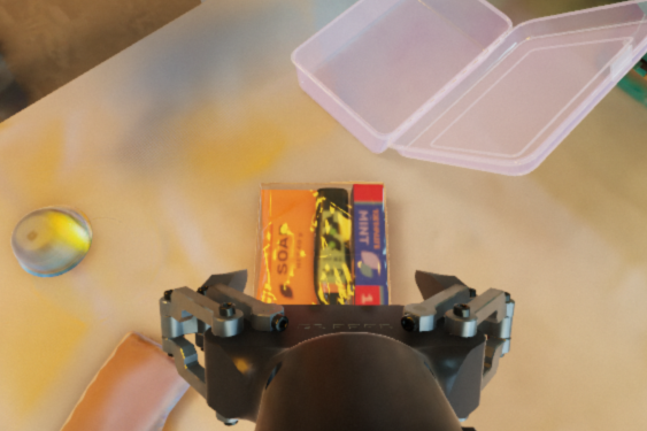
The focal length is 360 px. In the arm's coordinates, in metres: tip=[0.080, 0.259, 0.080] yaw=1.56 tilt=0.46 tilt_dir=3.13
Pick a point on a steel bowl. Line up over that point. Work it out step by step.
Steel bowl: pixel (32, 239)
Spot straight below the gripper: (328, 273)
Offset right in the picture ≈ -0.208 m
Offset up in the picture ≈ 0.024 m
Picture right, in the arm's axes = (cos(yaw), sin(yaw)) = (cos(1.56), sin(1.56)) = (0.011, 1.000)
Picture up, in the arm's axes = (-sin(yaw), cos(yaw)) = (-1.000, 0.011)
Move = offset right * picture right + offset up * picture up = -0.208 * (0.011, 1.000) + 0.024 * (-1.000, 0.011) = (-0.026, -0.208) m
Goal = tip + move = (0.080, 0.259) + (-0.026, -0.208) = (0.054, 0.051) m
Distance to move = sqrt((-0.026)^2 + (-0.208)^2) = 0.210 m
Already lined up (within 0.02 m)? 0.210 >= 0.02, so no
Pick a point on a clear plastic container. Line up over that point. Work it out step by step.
Clear plastic container: pixel (422, 77)
Spot straight below the gripper: (328, 273)
Offset right in the picture ≈ 0.086 m
Offset up in the picture ≈ 0.179 m
Picture right, in the arm's axes = (cos(yaw), sin(yaw)) = (cos(1.56), sin(1.56)) = (0.011, 1.000)
Picture up, in the arm's axes = (-sin(yaw), cos(yaw)) = (-1.000, 0.011)
Move = offset right * picture right + offset up * picture up = 0.086 * (0.011, 1.000) + 0.179 * (-1.000, 0.011) = (-0.178, 0.088) m
Goal = tip + move = (0.080, 0.259) + (-0.178, 0.088) = (-0.098, 0.347) m
Distance to move = sqrt((-0.178)^2 + 0.088^2) = 0.199 m
Already lined up (within 0.02 m)? 0.199 >= 0.02, so no
